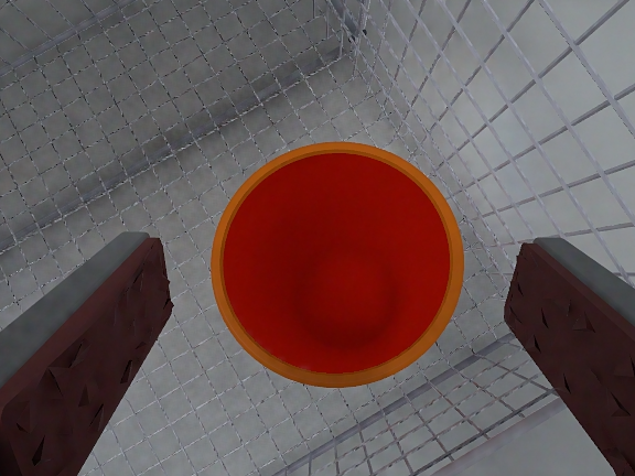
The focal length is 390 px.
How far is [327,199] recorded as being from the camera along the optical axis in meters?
0.15

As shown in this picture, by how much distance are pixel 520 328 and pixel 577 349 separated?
1.4 cm

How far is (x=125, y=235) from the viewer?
0.07m

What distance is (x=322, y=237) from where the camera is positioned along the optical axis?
179mm

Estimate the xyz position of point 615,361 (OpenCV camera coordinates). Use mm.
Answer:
(36, 15, 49)

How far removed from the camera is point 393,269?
178 mm

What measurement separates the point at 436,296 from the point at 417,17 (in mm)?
85

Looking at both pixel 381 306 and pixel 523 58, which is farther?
pixel 381 306

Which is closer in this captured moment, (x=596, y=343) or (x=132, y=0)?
(x=596, y=343)

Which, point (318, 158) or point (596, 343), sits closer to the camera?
point (596, 343)

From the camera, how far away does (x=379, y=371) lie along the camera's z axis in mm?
99

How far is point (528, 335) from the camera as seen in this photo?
0.224ft

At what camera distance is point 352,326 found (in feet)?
0.60

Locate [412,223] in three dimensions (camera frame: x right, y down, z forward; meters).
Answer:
(0.032, -0.005, 0.136)

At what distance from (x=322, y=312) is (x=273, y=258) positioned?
1.67 inches

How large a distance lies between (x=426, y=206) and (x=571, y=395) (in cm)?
7.1

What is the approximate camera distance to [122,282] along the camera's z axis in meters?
0.06
